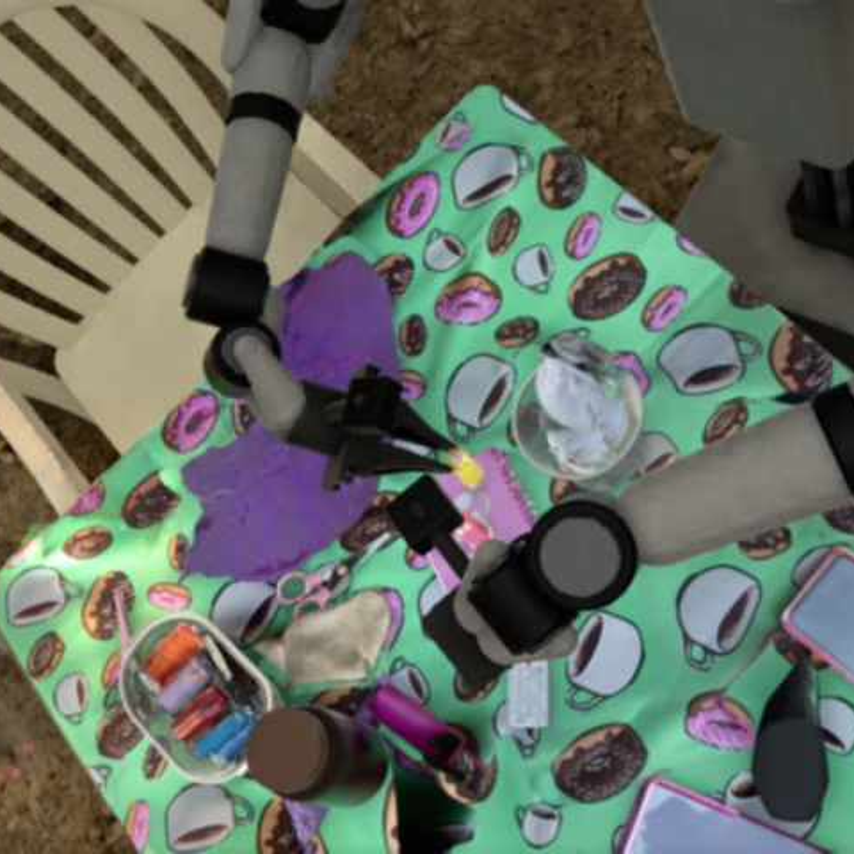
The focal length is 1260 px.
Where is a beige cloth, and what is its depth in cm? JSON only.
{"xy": [317, 641], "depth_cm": 116.2}
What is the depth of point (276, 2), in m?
1.07
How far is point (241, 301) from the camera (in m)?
1.03
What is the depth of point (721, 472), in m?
0.70
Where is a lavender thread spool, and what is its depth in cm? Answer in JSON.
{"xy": [198, 673], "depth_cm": 114.6}
